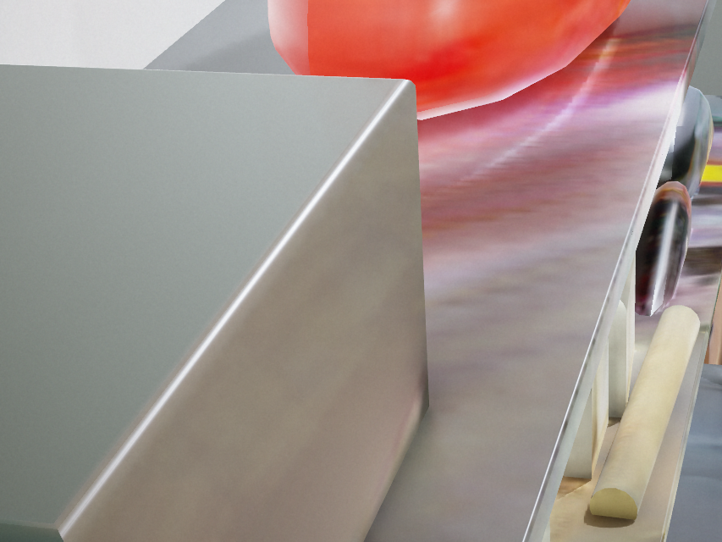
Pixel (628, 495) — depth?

It's roughly 102.8cm from the lens.

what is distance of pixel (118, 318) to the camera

Close to 42.9cm.

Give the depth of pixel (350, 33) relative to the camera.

Depth: 80.9cm.

